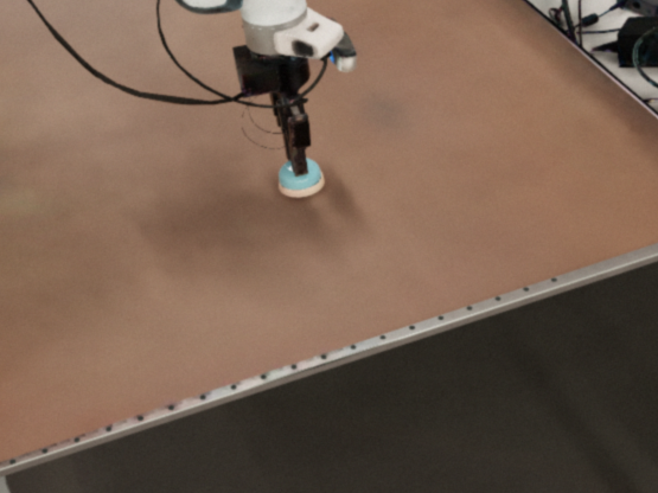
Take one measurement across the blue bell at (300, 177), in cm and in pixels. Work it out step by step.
Physical span ≈ 6.2 cm
Opposite edges: (278, 182), (322, 174)
Apparent span = √((322 - 278)² + (182 - 174)²) = 45 px
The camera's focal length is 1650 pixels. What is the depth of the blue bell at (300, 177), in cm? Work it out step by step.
Depth = focal length · physical span / apparent span = 1650 · 6.2 / 45 = 227.3 cm
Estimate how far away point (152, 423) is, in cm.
196.8
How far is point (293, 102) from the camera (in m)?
2.216
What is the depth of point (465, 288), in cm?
209.4
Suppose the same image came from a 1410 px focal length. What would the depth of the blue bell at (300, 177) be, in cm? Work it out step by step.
Depth = focal length · physical span / apparent span = 1410 · 6.2 / 45 = 194.3 cm
